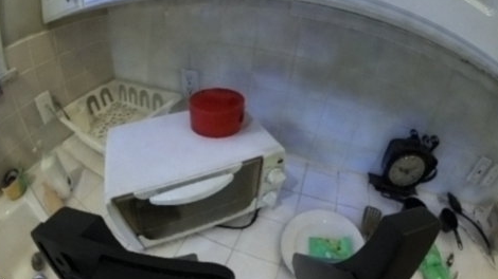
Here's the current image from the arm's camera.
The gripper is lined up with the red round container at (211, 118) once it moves 63 mm to the left and 54 mm up.
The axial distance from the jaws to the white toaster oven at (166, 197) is 151 mm.
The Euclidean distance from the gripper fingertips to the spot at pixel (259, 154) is 256 mm.
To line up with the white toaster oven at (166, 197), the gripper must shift left.
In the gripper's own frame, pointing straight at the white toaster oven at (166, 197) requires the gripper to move down.
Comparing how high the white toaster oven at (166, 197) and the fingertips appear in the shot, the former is higher.
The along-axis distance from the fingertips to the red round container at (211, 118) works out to 272 mm.
